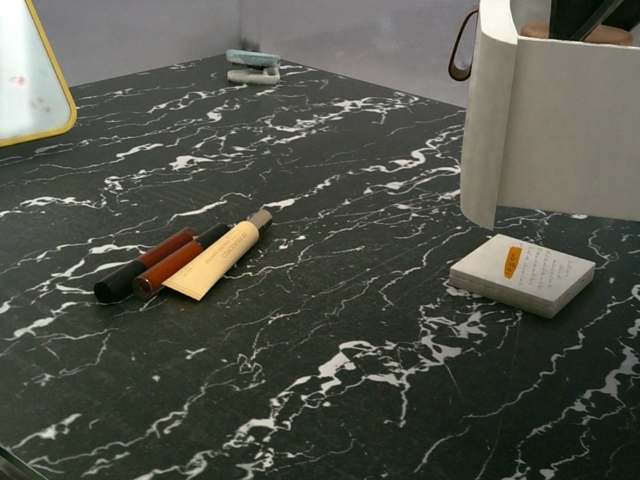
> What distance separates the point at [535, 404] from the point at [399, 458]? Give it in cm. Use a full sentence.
Measured in 3D, the distance from the point at [535, 404] to the point at [399, 458] is 9.9 cm.
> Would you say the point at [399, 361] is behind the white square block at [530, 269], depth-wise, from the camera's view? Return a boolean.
false
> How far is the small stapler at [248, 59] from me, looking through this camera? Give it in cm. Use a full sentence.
The estimated depth of the small stapler at [248, 59] from the camera is 112.6 cm.
